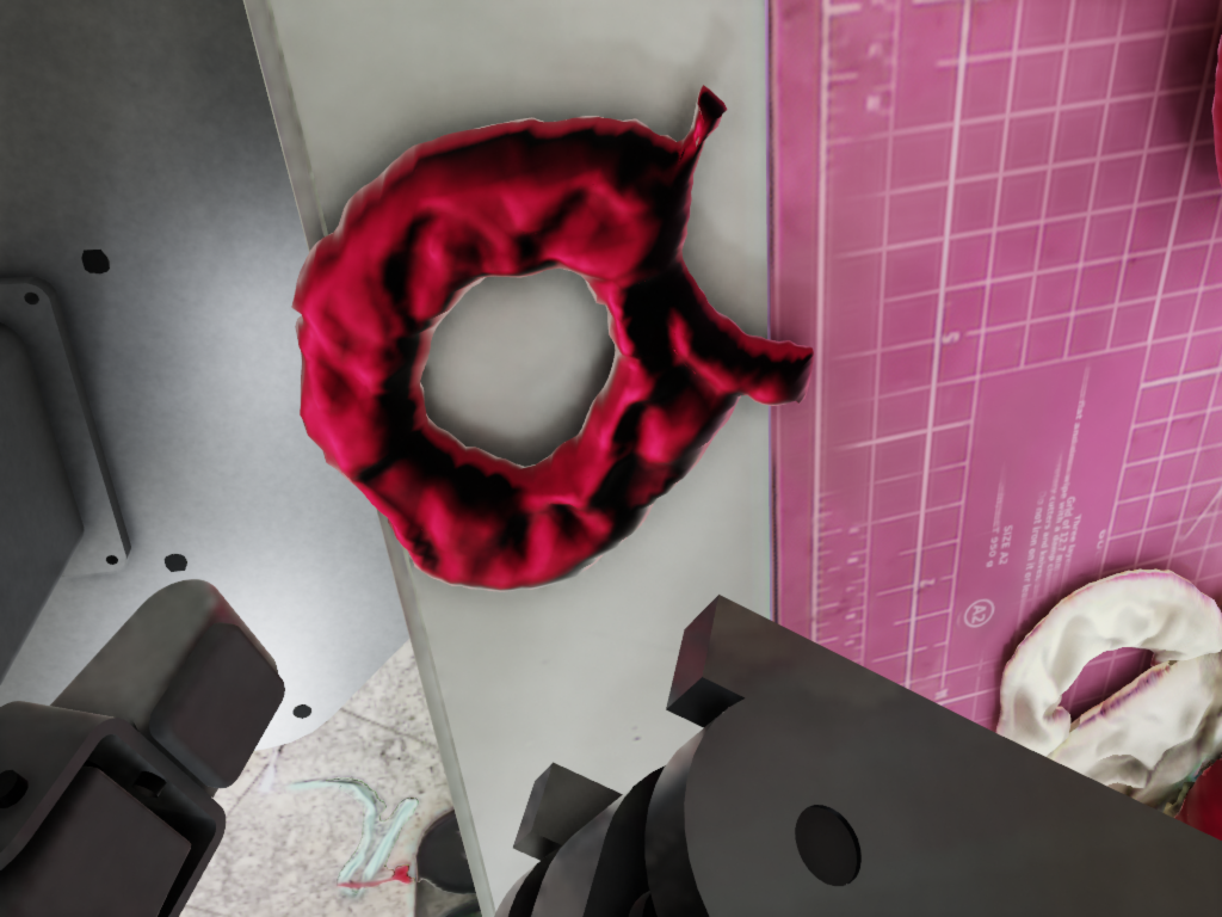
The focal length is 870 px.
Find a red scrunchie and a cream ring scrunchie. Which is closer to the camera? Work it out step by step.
Red scrunchie: at (603, 195), depth ~ 16.5 cm
Cream ring scrunchie: at (1161, 615), depth ~ 26.4 cm
Depths: 16.5 < 26.4
Closer: red scrunchie
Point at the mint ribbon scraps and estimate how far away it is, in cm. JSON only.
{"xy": [382, 838], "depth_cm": 125.6}
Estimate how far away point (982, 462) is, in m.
0.237
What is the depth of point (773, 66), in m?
0.177
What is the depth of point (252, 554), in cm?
54.8
